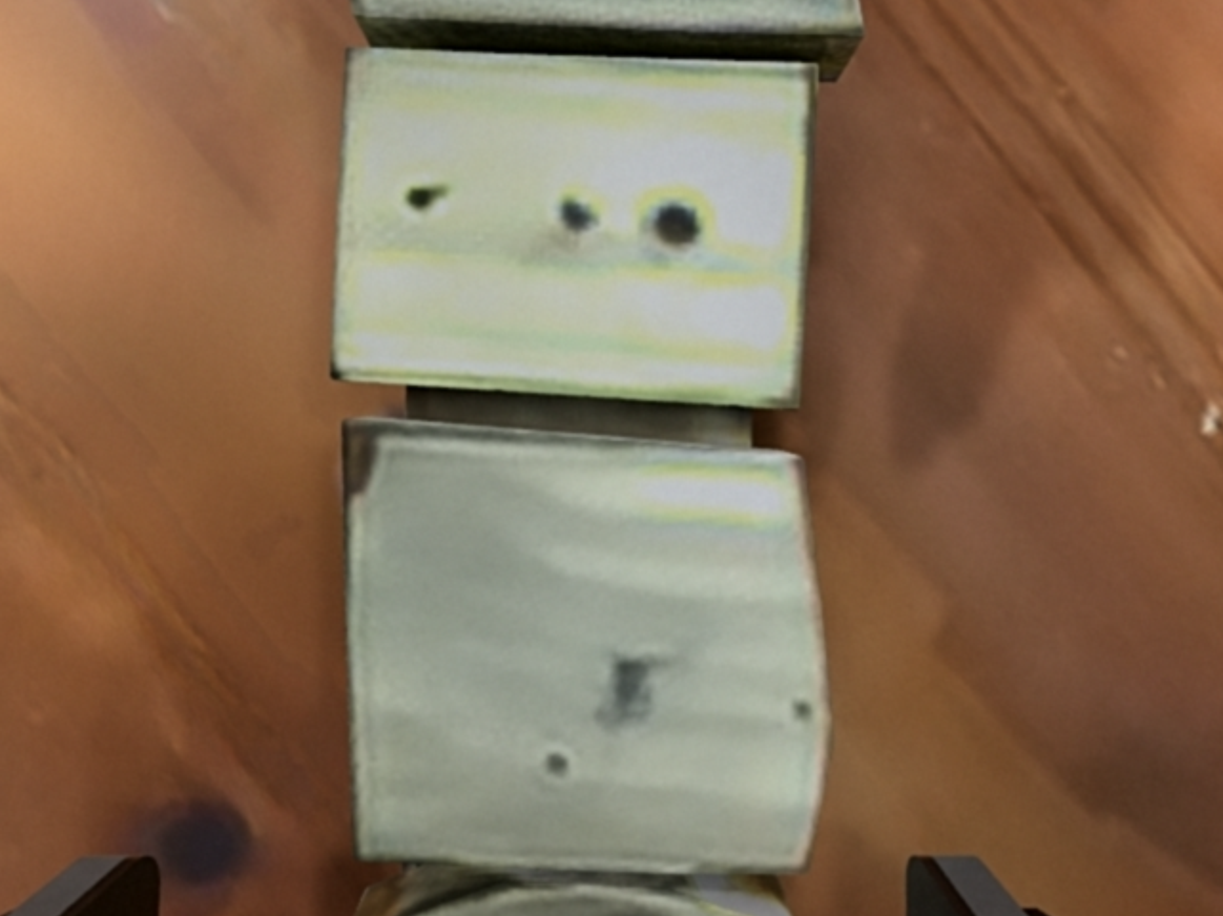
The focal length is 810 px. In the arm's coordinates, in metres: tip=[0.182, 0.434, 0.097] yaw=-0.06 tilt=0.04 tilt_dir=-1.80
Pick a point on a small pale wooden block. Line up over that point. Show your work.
Small pale wooden block: at (460, 166)
Spot straight below the gripper: (544, 868)
Gap right in the image ≈ -0.012 m
Gap up in the image ≈ 0.093 m
Image right, in the arm's axes = (cos(yaw), sin(yaw)) = (cos(-0.06), sin(-0.06)) = (0.998, -0.060)
Image up, in the arm's axes = (-sin(yaw), cos(yaw)) = (0.060, 0.998)
Move = gap right * image right + gap up * image up = -0.012 * (0.998, -0.060) + 0.093 * (0.060, 0.998) = (-0.006, 0.094) m
New position = tip + move = (0.182, 0.434) + (-0.006, 0.094) = (0.176, 0.528) m
Length of the move = sqrt((-0.006)^2 + 0.094^2) = 0.094 m
Lined up before moving (within 0.02 m)? 0.094 >= 0.02, so no
